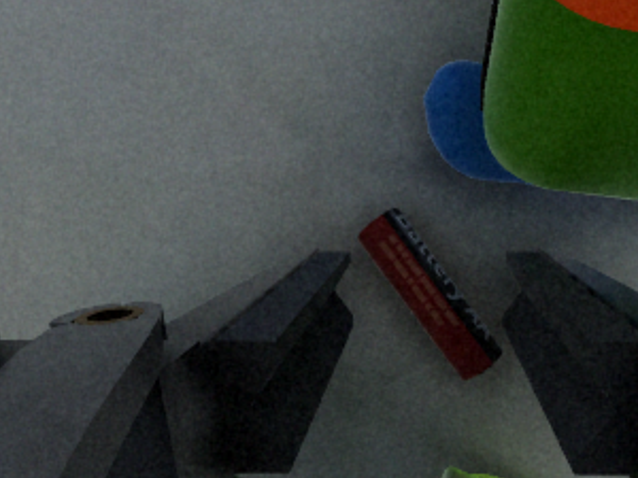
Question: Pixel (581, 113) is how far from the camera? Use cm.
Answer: 5.8 centimeters

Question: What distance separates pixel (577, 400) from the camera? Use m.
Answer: 0.059 meters

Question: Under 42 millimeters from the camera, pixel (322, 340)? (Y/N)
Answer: N

